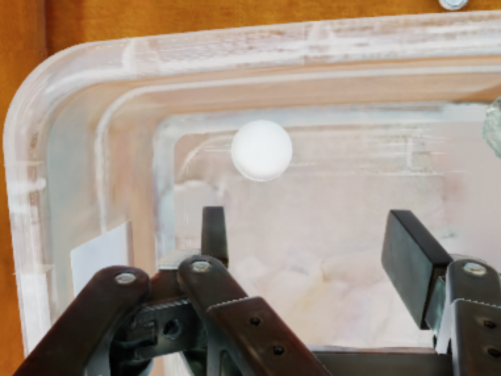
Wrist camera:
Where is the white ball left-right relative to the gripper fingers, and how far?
0.7 centimeters left.
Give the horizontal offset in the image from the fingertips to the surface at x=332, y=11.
4.1 centimeters right.
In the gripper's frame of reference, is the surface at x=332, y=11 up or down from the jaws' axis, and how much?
6.6 centimeters up.
